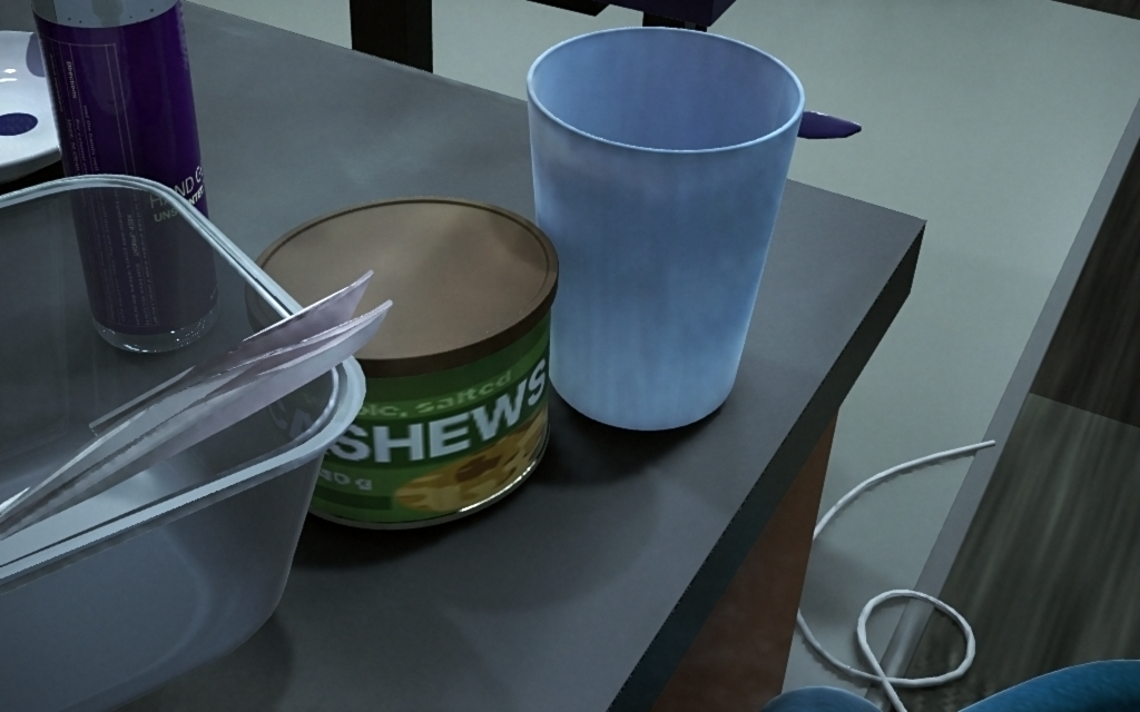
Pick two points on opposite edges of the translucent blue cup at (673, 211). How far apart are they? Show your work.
Physical size ≈ 14.0 cm
Edges: (660, 26), (689, 423)
Size in the image = √((689 - 660)² + (423 - 26)²) = 398 px
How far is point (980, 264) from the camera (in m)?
2.211
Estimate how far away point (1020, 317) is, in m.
2.100
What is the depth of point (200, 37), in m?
0.753
